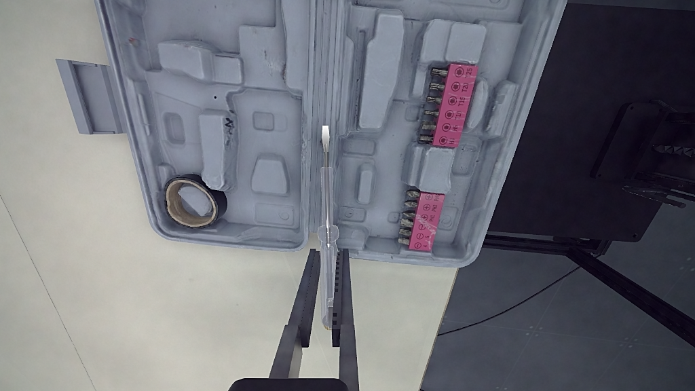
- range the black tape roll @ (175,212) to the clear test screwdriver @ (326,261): 13 centimetres
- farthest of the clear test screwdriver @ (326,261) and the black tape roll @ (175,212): the black tape roll
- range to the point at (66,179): 19 centimetres
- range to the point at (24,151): 18 centimetres
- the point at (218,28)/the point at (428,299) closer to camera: the point at (218,28)
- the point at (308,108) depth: 14 centimetres
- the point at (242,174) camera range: 17 centimetres
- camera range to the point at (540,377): 131 centimetres
